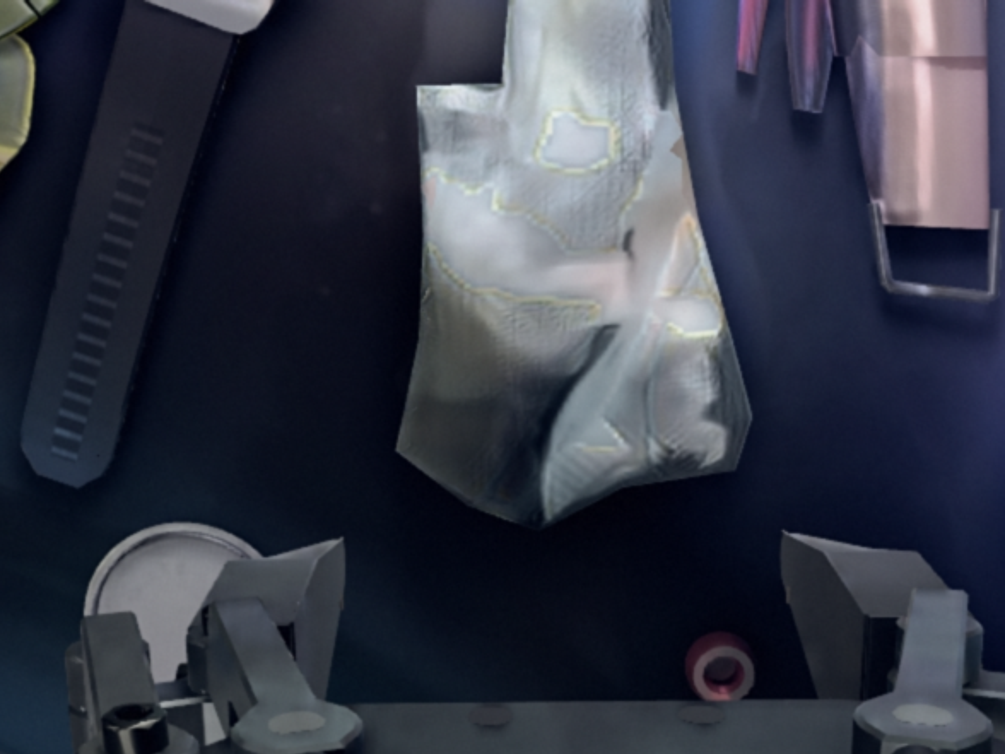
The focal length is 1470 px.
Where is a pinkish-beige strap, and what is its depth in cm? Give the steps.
Pixel: (930, 48)
Edge pixels: (861, 155), (987, 145)
Size in the image = sqrt((987 - 861)^2 + (155 - 145)^2) = 126 px
Actual size: about 2.4 cm
Distance from the camera = focal length * actual size / size in the image = 1470 * 2.4 / 126 = 28.0 cm
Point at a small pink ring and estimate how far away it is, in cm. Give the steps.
Pixel: (725, 657)
Edge pixels: (685, 665), (756, 665)
Size in the image = 756 - 685 = 71 px
Actual size: about 1.5 cm
Distance from the camera = focal length * actual size / size in the image = 1470 * 1.5 / 71 = 31.1 cm
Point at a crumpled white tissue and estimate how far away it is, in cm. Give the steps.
Pixel: (517, 323)
Edge pixels: (502, 71), (588, 504)
Size in the image = sqrt((588 - 502)^2 + (504 - 71)^2) = 441 px
Actual size: about 8.7 cm
Distance from the camera = focal length * actual size / size in the image = 1470 * 8.7 / 441 = 29.0 cm
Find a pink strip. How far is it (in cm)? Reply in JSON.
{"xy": [816, 62], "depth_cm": 27.9}
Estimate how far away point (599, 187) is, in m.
0.28
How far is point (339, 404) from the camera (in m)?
0.30
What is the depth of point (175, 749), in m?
0.12
